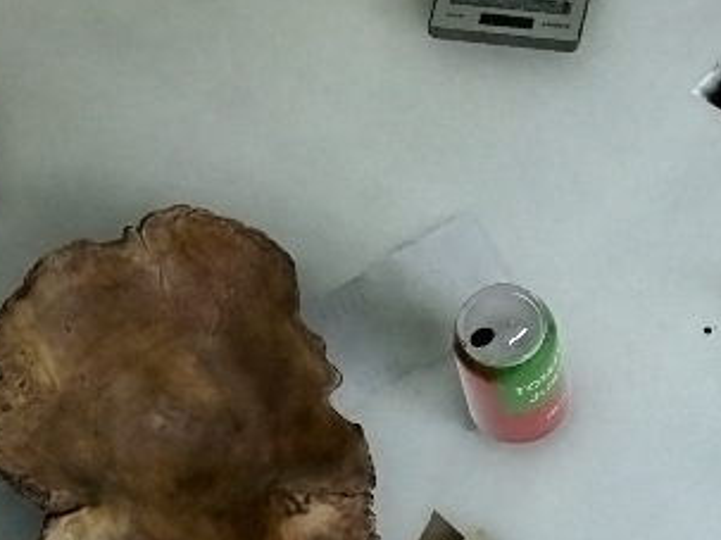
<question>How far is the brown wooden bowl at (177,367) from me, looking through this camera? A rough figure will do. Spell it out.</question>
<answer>Nine feet</answer>
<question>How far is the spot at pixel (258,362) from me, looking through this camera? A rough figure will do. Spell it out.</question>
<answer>Nine feet</answer>
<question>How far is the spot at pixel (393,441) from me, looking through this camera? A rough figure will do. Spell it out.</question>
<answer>Nine feet</answer>
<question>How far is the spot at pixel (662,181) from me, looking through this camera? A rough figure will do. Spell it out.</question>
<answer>Ten feet</answer>
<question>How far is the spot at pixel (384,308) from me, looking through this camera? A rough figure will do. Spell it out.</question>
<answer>Ten feet</answer>
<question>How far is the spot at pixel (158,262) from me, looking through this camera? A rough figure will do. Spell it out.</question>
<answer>Nine feet</answer>
